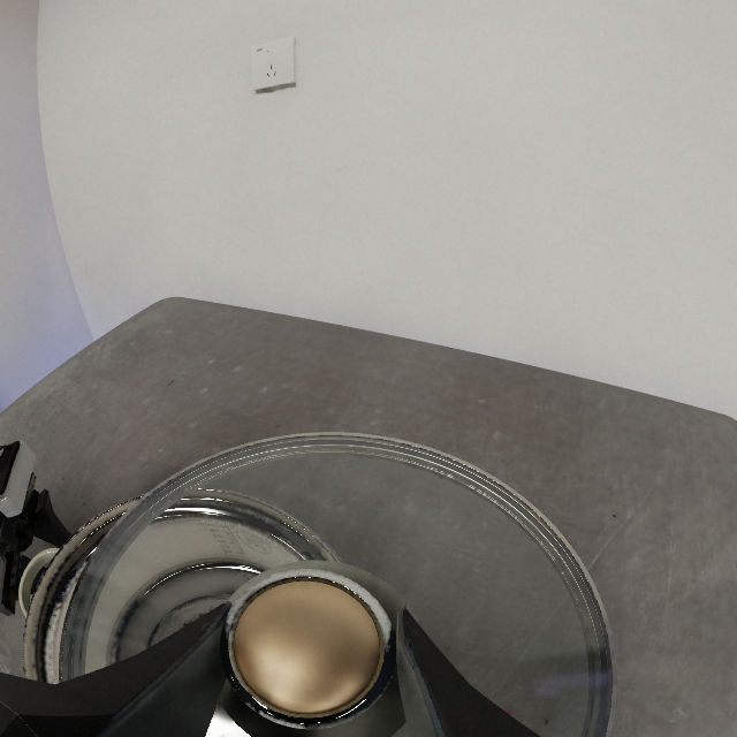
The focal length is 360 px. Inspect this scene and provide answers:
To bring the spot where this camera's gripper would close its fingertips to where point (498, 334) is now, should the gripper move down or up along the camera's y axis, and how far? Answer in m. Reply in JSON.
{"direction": "up", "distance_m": 0.131}

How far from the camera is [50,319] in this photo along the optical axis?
1004 mm

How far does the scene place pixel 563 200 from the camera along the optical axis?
42.8 cm

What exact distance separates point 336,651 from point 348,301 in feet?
2.069

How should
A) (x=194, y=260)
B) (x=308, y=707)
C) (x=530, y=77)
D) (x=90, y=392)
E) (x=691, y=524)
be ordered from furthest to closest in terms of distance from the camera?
(x=194, y=260) > (x=90, y=392) > (x=530, y=77) > (x=691, y=524) > (x=308, y=707)

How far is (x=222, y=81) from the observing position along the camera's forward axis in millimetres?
487

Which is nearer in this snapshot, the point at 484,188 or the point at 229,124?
the point at 484,188

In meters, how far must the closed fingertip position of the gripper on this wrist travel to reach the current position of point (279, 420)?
0.410

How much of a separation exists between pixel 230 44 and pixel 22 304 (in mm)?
1151

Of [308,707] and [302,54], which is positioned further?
[302,54]

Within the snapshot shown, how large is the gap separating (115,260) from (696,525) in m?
1.427

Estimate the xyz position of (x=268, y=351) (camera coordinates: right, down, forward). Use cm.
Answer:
(-17.6, -2.9, 62.3)

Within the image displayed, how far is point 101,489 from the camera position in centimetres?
36.4

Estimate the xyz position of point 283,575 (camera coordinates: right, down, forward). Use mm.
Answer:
(-23, 55, 84)

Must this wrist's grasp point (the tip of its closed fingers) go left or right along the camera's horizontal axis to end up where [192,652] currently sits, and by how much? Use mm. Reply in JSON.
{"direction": "left", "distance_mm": 24}

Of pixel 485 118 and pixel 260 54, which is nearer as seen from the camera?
pixel 485 118

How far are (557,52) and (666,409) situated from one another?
23.12 inches

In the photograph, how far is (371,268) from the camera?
0.612 m

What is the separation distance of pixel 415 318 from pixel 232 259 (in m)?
0.410

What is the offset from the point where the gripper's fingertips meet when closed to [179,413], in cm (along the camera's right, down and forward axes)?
(-26.7, -0.5, 40.2)

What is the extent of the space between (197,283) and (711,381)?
1.115 metres

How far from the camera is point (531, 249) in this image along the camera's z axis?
1.600ft

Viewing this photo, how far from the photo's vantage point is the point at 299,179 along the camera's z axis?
561 mm

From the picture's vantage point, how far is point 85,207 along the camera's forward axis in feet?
2.672

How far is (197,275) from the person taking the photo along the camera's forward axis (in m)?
0.781

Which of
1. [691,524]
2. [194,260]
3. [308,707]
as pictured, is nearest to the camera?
[308,707]

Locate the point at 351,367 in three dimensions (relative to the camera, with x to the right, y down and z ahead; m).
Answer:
(-0.027, -0.001, 0.582)
